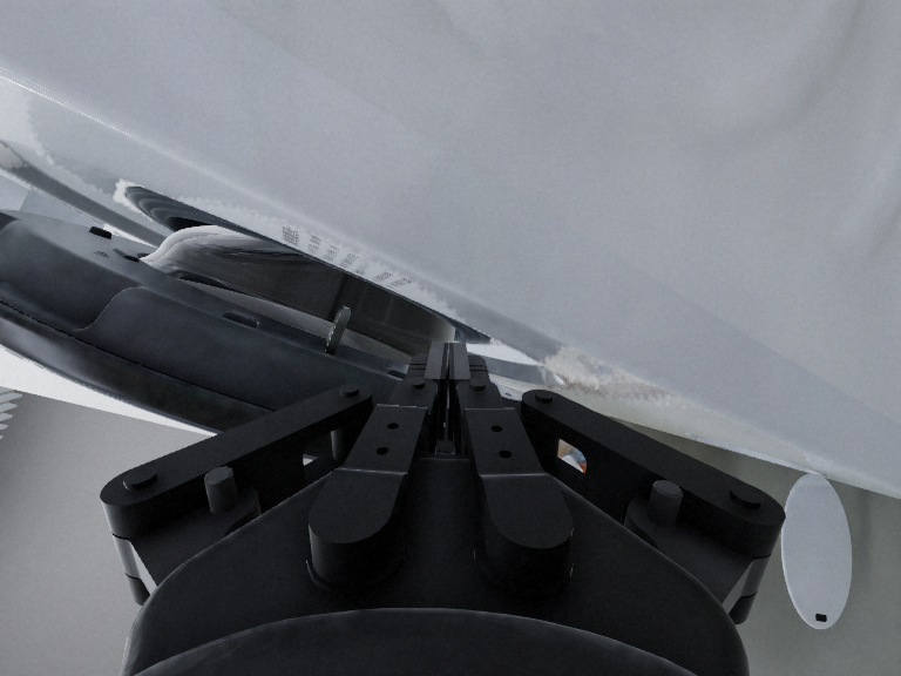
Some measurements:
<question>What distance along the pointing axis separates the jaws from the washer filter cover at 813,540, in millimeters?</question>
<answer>About 92 mm.</answer>
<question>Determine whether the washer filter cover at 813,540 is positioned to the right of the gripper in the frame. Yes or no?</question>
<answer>yes</answer>
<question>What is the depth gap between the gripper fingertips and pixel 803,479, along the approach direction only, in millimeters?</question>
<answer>110 mm from the fingertips.</answer>
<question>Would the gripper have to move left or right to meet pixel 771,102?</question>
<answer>Right, that's it.</answer>
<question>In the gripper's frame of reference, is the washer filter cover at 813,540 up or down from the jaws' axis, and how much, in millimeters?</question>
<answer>Move 177 mm down.</answer>
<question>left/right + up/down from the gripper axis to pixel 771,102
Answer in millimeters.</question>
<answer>Go 151 mm to the right and 107 mm up.</answer>
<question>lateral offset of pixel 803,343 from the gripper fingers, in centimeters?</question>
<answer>Best guess: 18.4 cm to the right.</answer>
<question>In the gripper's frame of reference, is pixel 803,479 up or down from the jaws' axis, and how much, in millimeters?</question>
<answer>For the arm to point straight at pixel 803,479, its up/down shift in the gripper's frame is 137 mm down.</answer>
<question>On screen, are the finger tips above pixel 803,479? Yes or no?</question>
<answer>Yes.</answer>
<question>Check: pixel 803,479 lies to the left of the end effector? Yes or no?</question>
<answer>no</answer>
